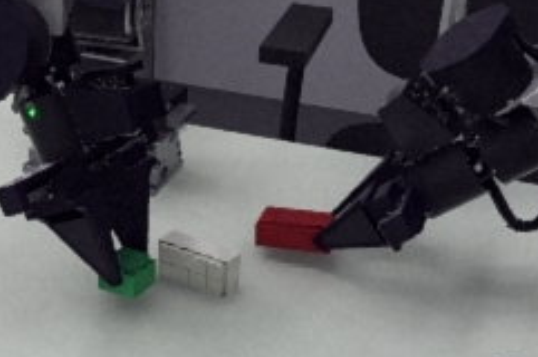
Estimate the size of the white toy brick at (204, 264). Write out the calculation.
Real span ≈ 6.7 cm
Edge pixels: (158, 249), (238, 276)
Apparent span = sqrt((238 - 158)^2 + (276 - 249)^2) = 84 px
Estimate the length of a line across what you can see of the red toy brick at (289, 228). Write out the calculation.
Real span ≈ 5.3 cm
Edge pixels: (254, 225), (318, 232)
Apparent span = sqrt((318 - 254)^2 + (232 - 225)^2) = 64 px
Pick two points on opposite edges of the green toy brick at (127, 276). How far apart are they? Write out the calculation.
Real span ≈ 3.6 cm
Edge pixels: (122, 294), (137, 250)
Apparent span = sqrt((137 - 122)^2 + (294 - 250)^2) = 46 px
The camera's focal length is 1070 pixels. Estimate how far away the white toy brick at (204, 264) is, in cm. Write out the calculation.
Depth = focal length * real span / apparent span = 1070 * 6.7 / 84 = 85.3 cm
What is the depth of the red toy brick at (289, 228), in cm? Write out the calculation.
Depth = focal length * real span / apparent span = 1070 * 5.3 / 64 = 88.6 cm
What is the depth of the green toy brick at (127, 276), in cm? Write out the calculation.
Depth = focal length * real span / apparent span = 1070 * 3.6 / 46 = 83.7 cm
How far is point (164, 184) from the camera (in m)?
1.002
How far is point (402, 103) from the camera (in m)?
0.795
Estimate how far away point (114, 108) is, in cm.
72.0
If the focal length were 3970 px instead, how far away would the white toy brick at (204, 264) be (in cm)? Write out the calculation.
Depth = focal length * real span / apparent span = 3970 * 6.7 / 84 = 316.7 cm
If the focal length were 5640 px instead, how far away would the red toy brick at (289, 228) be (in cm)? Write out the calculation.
Depth = focal length * real span / apparent span = 5640 * 5.3 / 64 = 467.1 cm
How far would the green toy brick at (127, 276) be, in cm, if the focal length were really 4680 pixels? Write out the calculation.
Depth = focal length * real span / apparent span = 4680 * 3.6 / 46 = 366.3 cm
